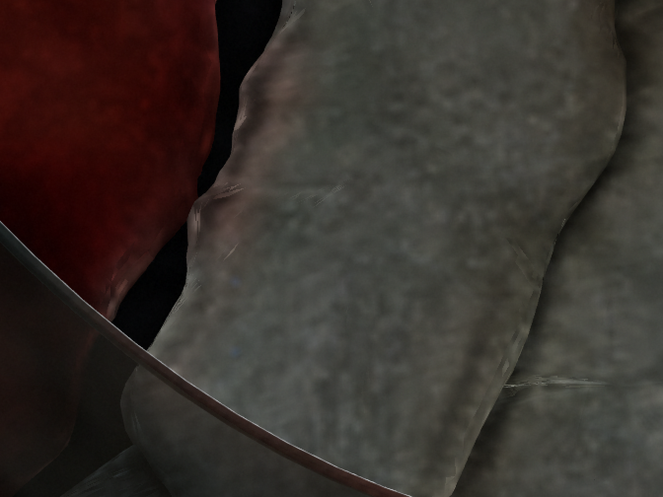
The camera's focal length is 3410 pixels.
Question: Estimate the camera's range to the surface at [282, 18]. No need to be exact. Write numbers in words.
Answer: Seventy centimetres.

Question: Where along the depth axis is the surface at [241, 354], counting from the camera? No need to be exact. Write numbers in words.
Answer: Sixty-three centimetres.

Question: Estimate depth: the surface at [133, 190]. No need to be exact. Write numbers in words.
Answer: Sixty-six centimetres.

